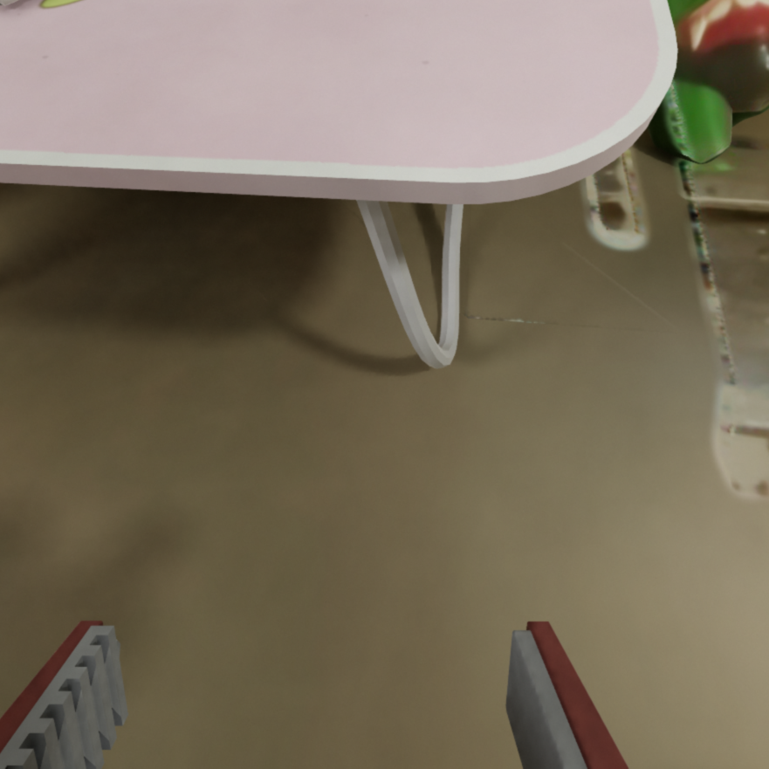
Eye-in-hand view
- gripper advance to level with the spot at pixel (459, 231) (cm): 31.1
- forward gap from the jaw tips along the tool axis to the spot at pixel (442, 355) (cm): 21.8
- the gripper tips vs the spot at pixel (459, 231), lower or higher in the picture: lower
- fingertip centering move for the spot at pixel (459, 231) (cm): 8.2 to the right and 8.0 up
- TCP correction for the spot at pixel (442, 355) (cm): 5.7 to the right and 0.2 up
